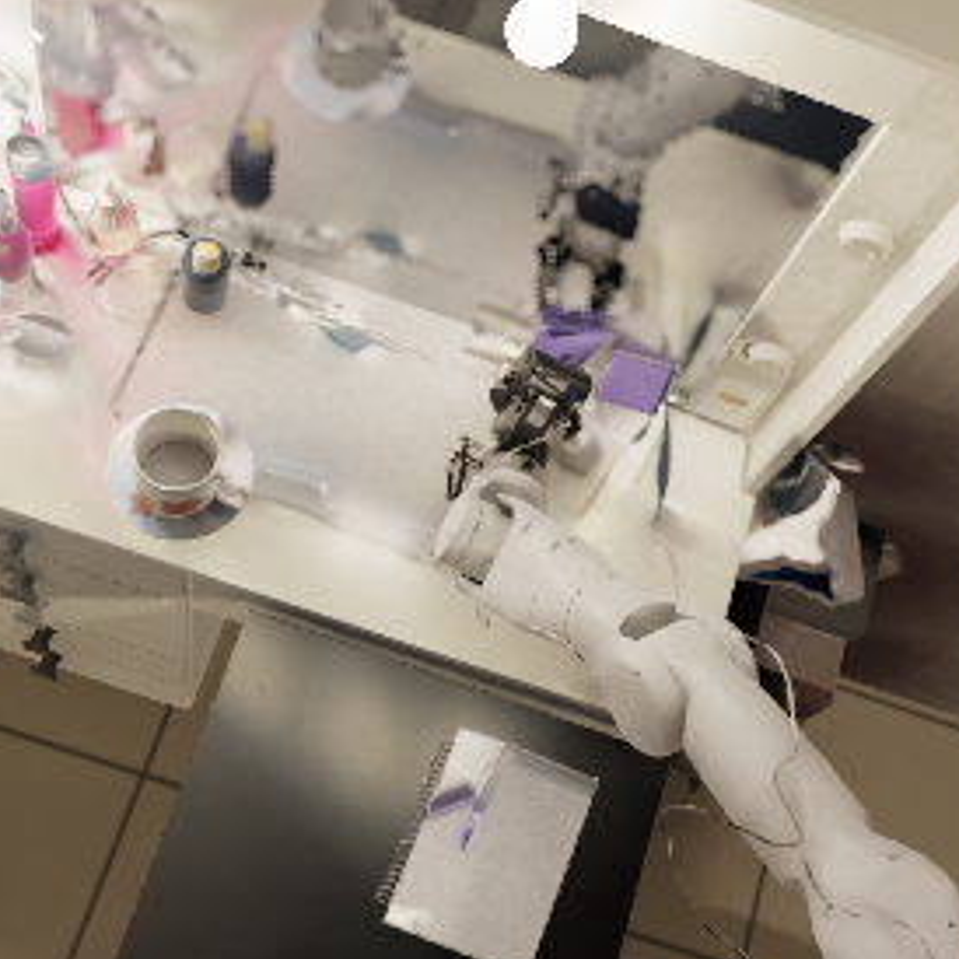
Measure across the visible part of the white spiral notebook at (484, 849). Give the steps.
Actual size ~ 20.8 cm
Opposite edges: (446, 947), (525, 749)
Size in pixels = sqrt((525 - 446)**2 + (947 - 749)**2) = 213 px
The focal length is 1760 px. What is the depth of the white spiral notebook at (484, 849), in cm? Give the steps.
Distance = focal length * actual size / size in pixels = 1760 * 20.8 / 213 = 171.9 cm
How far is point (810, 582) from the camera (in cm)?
205.1
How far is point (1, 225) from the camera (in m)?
1.777
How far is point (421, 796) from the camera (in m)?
1.796
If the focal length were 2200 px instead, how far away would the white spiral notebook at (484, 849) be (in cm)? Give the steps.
Distance = focal length * actual size / size in pixels = 2200 * 20.8 / 213 = 214.8 cm
